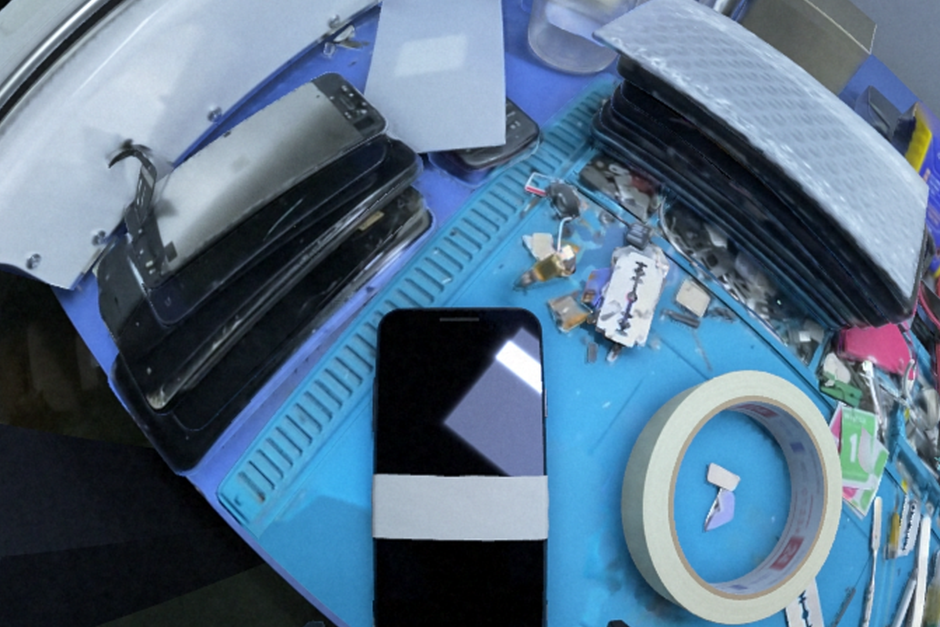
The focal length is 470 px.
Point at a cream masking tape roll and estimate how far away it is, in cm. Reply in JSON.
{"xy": [646, 515], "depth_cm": 15.6}
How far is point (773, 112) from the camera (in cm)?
14.4
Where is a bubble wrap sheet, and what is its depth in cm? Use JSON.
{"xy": [855, 177], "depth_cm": 13.8}
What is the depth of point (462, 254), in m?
0.204
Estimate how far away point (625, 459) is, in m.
0.185
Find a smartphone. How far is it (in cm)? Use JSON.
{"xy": [450, 415], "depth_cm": 18.2}
